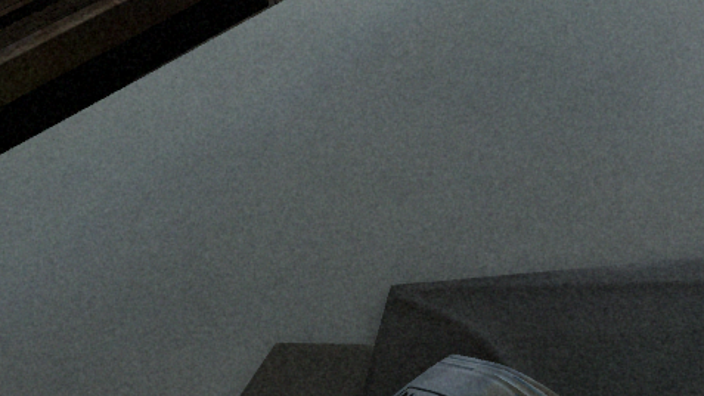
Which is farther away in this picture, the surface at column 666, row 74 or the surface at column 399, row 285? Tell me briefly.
The surface at column 666, row 74, I'd say.
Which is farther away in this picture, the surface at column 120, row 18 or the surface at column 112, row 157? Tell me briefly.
The surface at column 120, row 18, I'd say.
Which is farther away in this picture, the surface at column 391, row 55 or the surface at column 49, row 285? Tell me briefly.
The surface at column 391, row 55, I'd say.
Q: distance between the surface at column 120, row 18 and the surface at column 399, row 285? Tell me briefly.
Just about 468mm.
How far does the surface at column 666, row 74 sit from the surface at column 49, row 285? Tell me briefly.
Straight line: 283mm.
